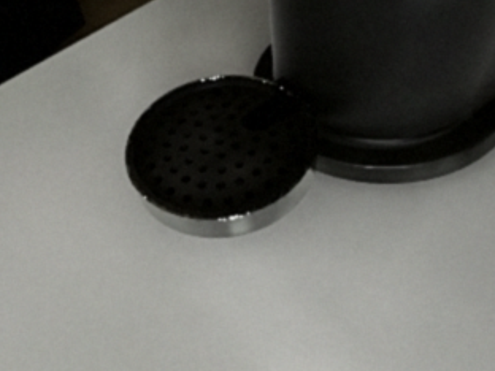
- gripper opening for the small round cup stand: 3.4 inches
